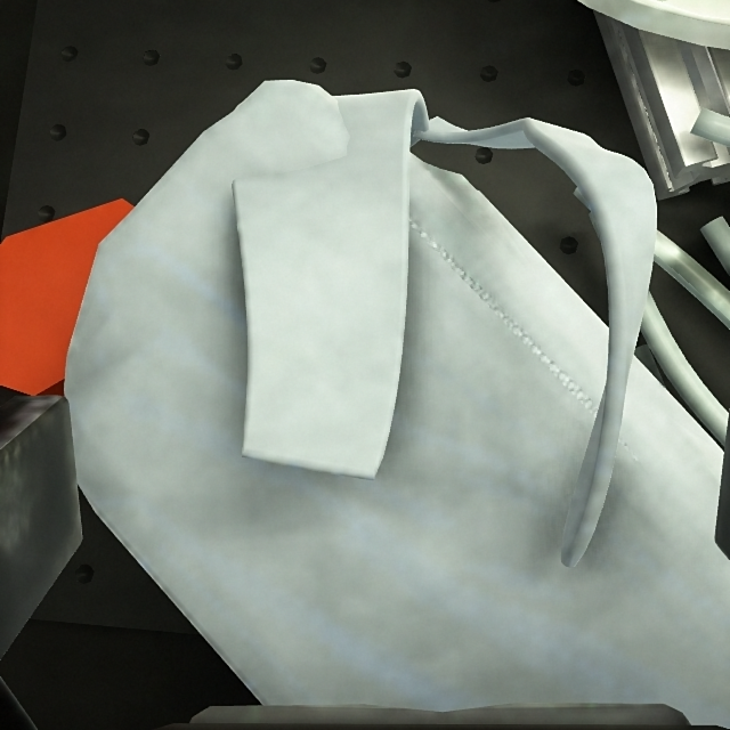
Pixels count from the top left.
<question>What's the camera's distance to the spot at (256, 656) (cm)? Reply in plain English.</question>
<answer>The depth is 15.7 centimeters.</answer>
<question>For the spot at (126, 153) and the spot at (388, 577), which is farther from the camera? Reply in plain English.</question>
<answer>My answer is the spot at (126, 153).</answer>
<question>Work out whether the spot at (608, 212) or the spot at (535, 373) is the more distant one. Reply in plain English.</question>
<answer>The spot at (535, 373) is farther.</answer>
<question>In this picture, how far from the camera is the spot at (382, 479) (cm)? Reply in plain English.</question>
<answer>I'd say 14.1 centimeters.</answer>
<question>what is distance of the spot at (414, 645) to the camera
(Unit: cm) Reply in plain English.</question>
<answer>Estimated at 14.6 centimeters.</answer>
<question>Can you measure the spot at (256, 656) to the spot at (608, 212) (cm)? Reply in plain English.</question>
<answer>I get 10.2 centimeters.</answer>
